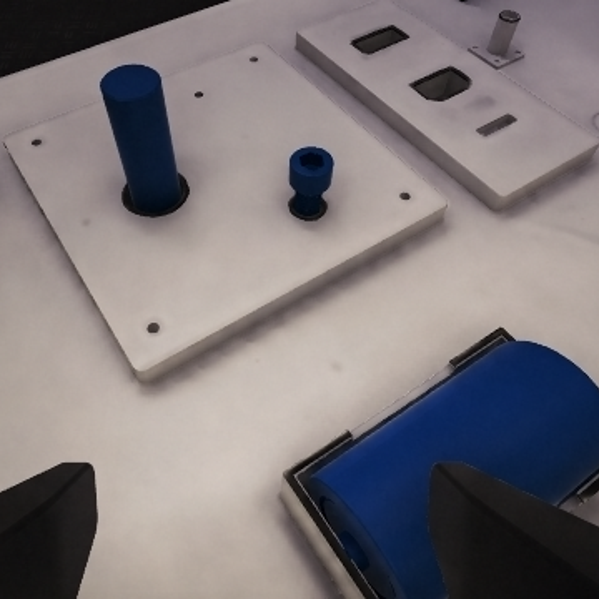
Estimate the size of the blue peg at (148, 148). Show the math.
Physical size ≈ 4.4 cm
Edge pixels: (125, 65), (166, 209)
Size in pixels = sqrt((166 - 125)^2 + (209 - 65)^2) = 150 px
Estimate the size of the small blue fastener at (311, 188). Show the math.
Physical size ≈ 2.1 cm
Edge pixels: (311, 146), (311, 215)
Size in pixels = 215 - 146 = 69 px
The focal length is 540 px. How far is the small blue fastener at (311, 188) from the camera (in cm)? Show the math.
Depth = focal length * physical size / size in pixels = 540 * 2.1 / 69 = 16.4 cm
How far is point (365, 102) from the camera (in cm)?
21.0
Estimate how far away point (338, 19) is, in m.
0.233
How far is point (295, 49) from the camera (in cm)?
23.4
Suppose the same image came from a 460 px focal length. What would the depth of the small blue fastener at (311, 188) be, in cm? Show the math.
Depth = focal length * physical size / size in pixels = 460 * 2.1 / 69 = 14.0 cm
